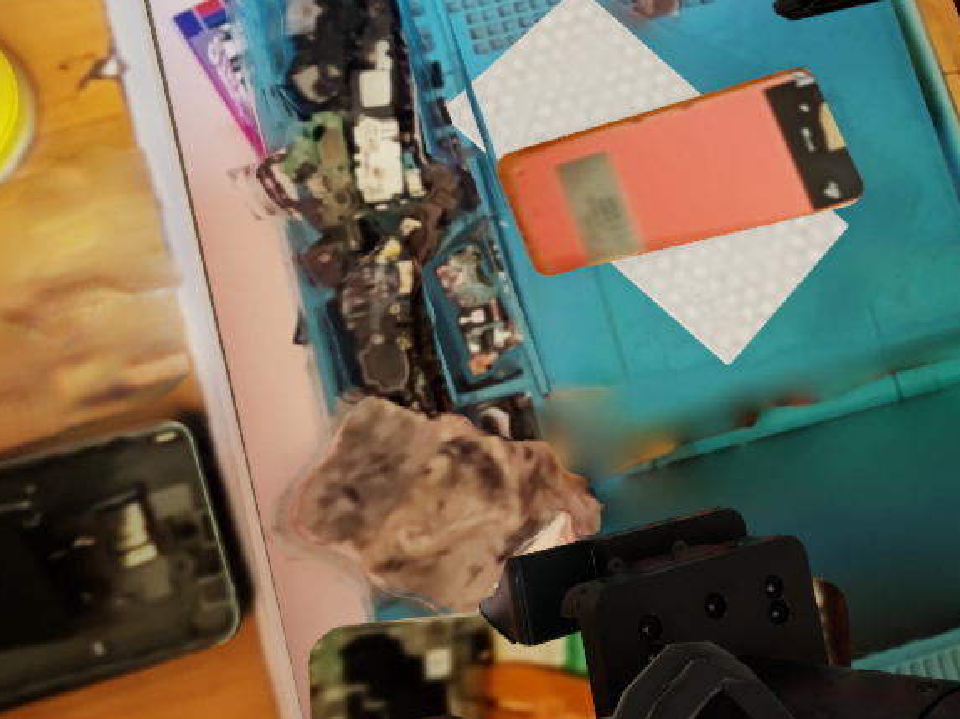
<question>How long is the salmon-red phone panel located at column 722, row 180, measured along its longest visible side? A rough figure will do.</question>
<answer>6 in</answer>
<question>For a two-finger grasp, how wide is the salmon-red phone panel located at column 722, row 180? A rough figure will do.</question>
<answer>3 in</answer>
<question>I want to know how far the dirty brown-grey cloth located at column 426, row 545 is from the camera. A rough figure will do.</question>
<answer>16 in</answer>
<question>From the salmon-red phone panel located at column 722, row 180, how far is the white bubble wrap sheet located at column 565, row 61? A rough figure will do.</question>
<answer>4 in</answer>
